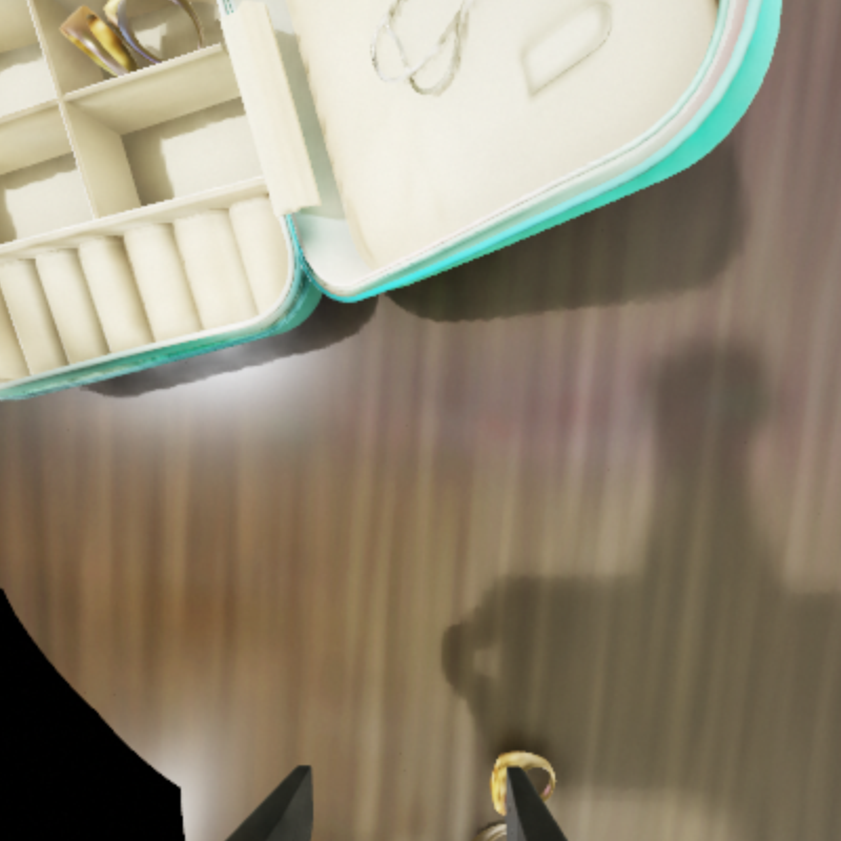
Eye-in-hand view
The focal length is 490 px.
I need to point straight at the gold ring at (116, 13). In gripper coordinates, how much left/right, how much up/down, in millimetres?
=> Move 72mm to the left and 172mm up.
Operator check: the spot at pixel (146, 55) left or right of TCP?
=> Left, I think.
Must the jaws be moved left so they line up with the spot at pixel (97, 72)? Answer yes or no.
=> yes
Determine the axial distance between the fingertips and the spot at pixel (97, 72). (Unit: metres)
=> Close to 0.047m.
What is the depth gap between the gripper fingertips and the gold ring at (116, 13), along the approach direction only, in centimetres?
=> 3.4cm from the fingertips.
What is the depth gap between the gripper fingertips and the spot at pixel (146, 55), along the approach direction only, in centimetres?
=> That'd be 4.4cm.
